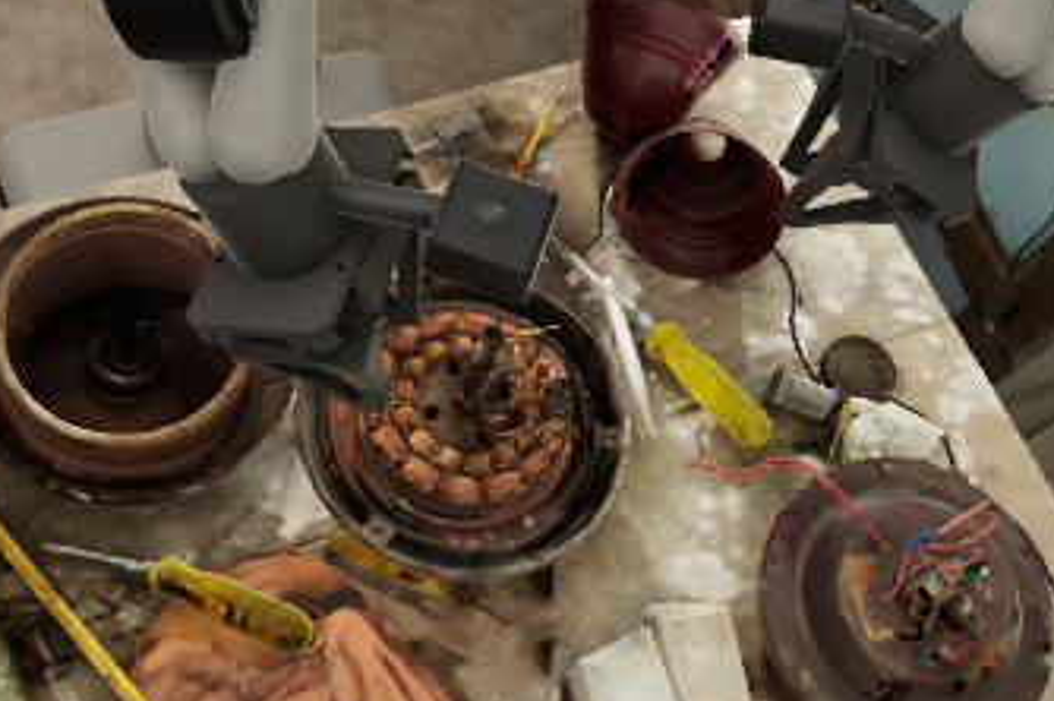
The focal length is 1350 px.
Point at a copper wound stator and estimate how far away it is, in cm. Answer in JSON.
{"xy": [468, 437], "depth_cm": 77.9}
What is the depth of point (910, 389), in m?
0.919
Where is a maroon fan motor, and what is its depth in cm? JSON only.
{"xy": [840, 598], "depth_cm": 78.3}
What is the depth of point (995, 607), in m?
0.799
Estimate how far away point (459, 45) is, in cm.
188.0
